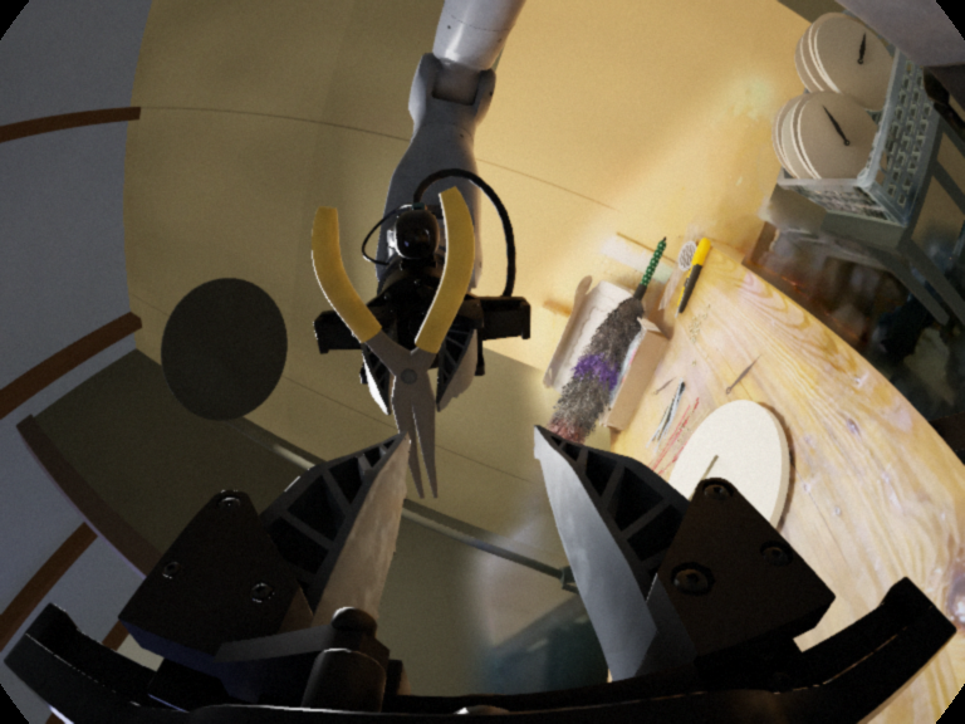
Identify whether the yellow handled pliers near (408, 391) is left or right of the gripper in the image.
Left.
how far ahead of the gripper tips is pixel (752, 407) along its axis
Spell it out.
Nineteen centimetres.
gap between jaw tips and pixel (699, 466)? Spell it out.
Thirty-eight centimetres.
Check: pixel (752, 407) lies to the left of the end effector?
Nope.
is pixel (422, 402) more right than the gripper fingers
Nope.
